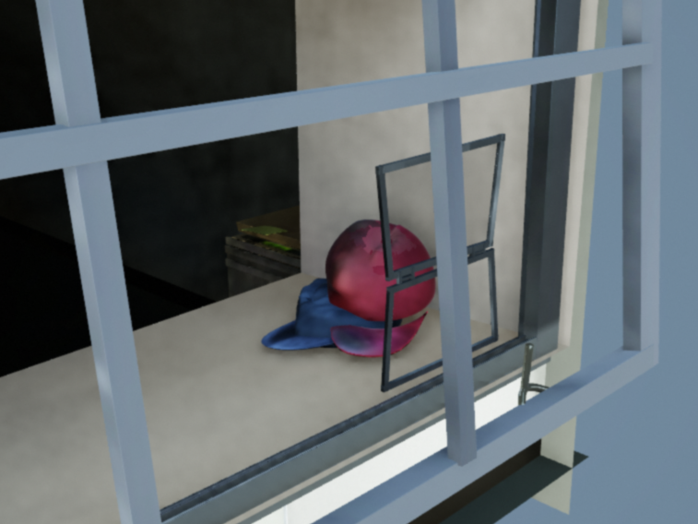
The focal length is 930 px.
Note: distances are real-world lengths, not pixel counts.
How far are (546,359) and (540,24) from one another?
1.623 feet

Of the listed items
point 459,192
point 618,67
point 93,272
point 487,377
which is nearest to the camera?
point 93,272

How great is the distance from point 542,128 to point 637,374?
0.36 metres

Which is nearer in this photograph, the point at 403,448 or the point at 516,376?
the point at 516,376

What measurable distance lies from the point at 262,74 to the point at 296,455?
85.92 inches

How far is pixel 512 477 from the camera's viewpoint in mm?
2498

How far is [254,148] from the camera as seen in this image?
319.8 cm

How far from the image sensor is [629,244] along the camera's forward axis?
1.23m

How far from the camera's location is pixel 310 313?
145.5 centimetres

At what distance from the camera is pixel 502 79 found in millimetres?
946

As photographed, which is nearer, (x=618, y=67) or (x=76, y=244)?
(x=76, y=244)

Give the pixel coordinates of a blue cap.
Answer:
(311,316)

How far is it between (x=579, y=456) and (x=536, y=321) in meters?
1.36

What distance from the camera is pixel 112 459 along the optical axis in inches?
27.46

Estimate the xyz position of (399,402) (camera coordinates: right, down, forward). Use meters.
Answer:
(0.065, 0.181, 1.198)

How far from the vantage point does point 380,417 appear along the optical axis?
1147 millimetres

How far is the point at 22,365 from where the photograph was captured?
3229 mm

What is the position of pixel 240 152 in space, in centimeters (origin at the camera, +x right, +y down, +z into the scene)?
(-37.8, -37.9, 325.7)
